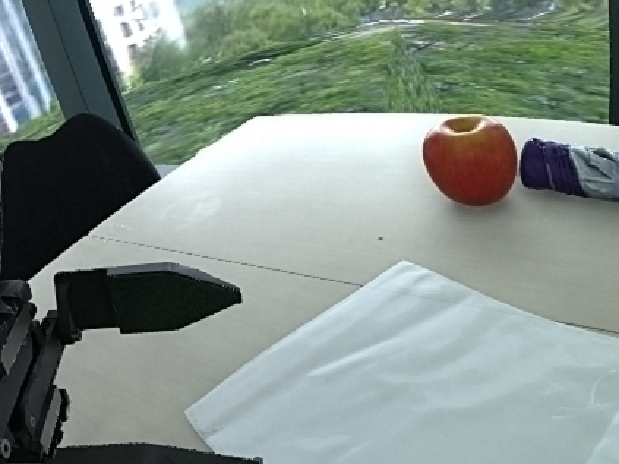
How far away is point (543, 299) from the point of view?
0.329 meters

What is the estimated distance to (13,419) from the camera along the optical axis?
0.136 m

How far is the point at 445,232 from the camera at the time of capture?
1.417 feet

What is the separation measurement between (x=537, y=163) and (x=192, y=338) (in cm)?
35.6

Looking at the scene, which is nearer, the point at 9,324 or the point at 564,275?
the point at 9,324

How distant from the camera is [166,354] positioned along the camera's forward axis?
37.1cm

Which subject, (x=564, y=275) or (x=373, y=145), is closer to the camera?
(x=564, y=275)

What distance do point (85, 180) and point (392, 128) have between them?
0.626m

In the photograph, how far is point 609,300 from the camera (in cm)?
31.0

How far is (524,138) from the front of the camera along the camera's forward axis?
22.52 inches

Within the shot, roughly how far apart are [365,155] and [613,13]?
514mm

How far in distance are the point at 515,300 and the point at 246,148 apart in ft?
1.672

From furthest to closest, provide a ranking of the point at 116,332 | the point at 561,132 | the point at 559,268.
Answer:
1. the point at 561,132
2. the point at 116,332
3. the point at 559,268

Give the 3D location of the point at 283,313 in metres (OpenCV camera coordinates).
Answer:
(-0.021, 0.065, 0.384)

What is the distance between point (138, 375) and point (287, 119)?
1.869ft

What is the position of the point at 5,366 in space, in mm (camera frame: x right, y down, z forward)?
(-92, 38, 123)

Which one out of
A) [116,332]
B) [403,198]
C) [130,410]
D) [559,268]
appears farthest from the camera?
[403,198]

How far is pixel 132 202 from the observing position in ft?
2.195

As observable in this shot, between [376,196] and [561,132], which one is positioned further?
[561,132]

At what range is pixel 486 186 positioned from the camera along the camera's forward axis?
16.67 inches

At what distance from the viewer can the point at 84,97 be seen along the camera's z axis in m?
1.604

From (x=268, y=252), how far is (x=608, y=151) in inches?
13.51

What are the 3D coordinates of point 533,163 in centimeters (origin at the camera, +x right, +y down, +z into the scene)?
(21.7, -7.0, 43.8)
